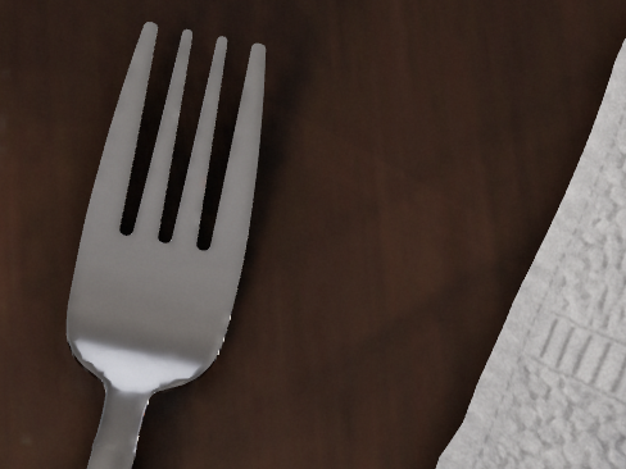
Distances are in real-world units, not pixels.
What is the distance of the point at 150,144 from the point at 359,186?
0.122 feet

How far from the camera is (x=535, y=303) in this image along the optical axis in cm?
52.2

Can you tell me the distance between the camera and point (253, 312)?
1.714 feet

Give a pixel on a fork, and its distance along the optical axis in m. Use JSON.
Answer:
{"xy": [118, 317], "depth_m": 0.517}

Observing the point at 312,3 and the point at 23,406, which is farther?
the point at 312,3

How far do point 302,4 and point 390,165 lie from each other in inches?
1.41

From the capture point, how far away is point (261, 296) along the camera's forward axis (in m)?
0.524

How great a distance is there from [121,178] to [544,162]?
7.5 cm

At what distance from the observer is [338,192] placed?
1.751ft

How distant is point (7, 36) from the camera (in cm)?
54.3

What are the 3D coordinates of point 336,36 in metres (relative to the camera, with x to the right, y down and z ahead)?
(0.004, -0.036, 0.548)

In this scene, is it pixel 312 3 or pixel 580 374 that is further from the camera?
pixel 312 3

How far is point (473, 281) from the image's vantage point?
0.528m

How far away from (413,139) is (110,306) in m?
0.063

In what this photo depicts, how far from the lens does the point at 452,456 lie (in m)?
0.505

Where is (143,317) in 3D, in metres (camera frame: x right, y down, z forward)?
(-0.029, 0.014, 0.518)

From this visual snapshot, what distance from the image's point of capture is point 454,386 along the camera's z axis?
51.9 cm
